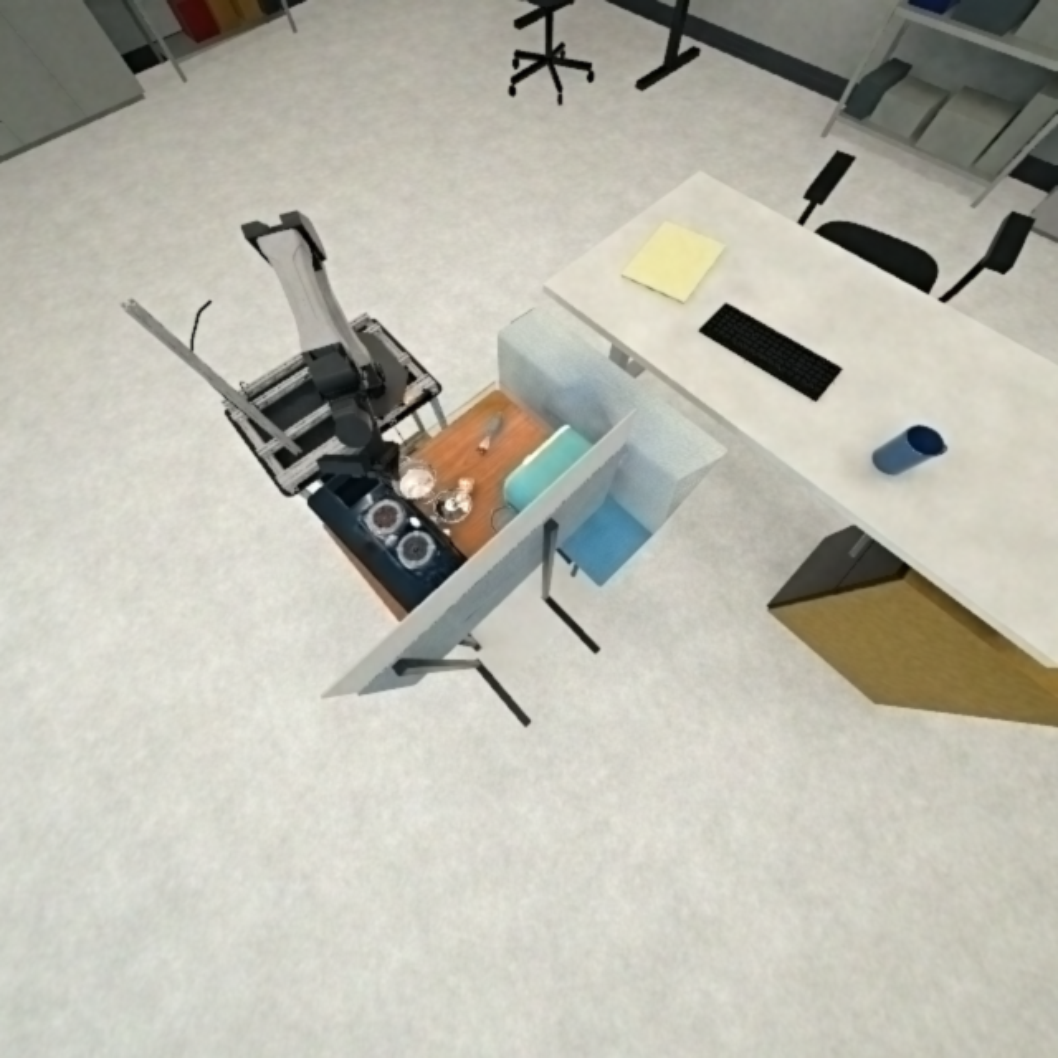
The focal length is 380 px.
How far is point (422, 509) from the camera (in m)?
0.942
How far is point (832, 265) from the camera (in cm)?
113.7
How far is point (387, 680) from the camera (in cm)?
69.5
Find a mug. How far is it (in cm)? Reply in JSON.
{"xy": [908, 447], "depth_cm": 82.7}
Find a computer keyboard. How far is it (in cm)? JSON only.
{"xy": [805, 372], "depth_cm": 99.5}
